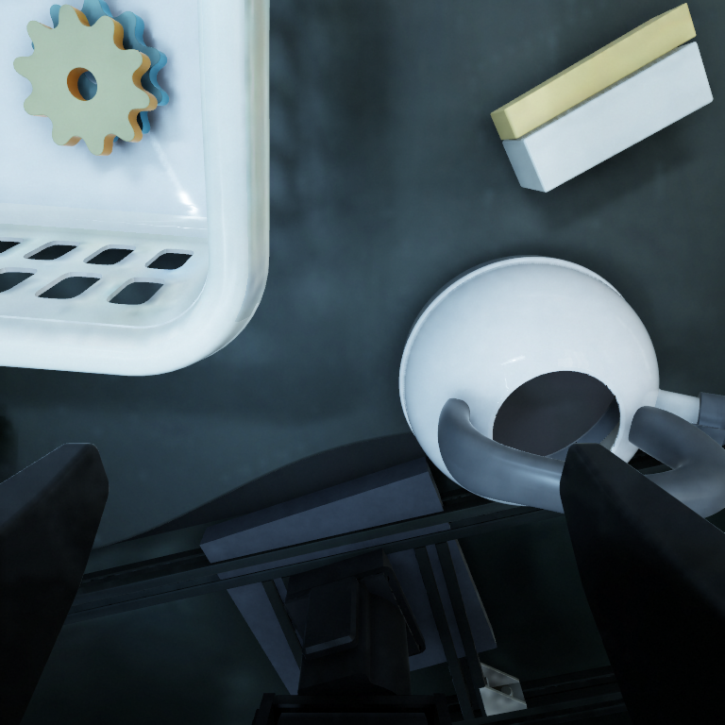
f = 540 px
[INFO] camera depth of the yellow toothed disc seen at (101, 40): 212 mm
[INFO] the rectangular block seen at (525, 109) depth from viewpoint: 215 mm
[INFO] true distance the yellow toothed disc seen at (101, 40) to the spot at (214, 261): 127 mm
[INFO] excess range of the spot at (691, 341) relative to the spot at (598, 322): 64 mm
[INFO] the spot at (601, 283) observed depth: 242 mm
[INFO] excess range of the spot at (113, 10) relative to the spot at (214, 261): 69 mm
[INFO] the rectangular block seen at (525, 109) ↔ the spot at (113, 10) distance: 176 mm
